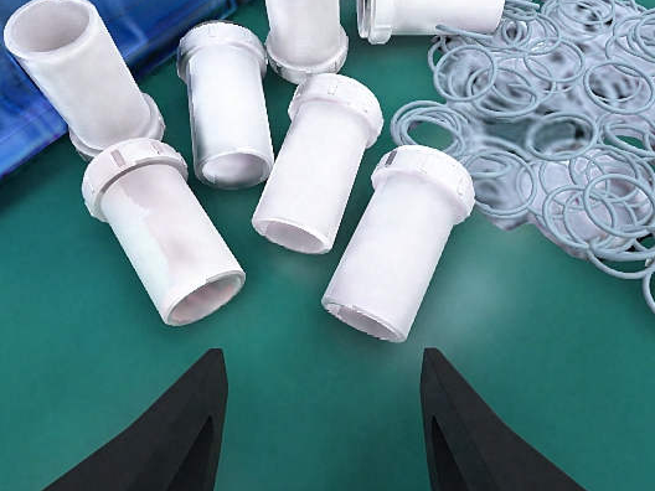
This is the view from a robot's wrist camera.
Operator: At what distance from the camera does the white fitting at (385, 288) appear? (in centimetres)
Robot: 12.4
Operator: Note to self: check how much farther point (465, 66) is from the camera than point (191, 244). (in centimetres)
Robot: 5.0
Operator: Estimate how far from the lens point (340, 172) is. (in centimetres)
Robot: 14.3
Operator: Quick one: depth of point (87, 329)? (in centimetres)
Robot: 14.9
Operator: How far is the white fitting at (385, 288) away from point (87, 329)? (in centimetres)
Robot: 9.0
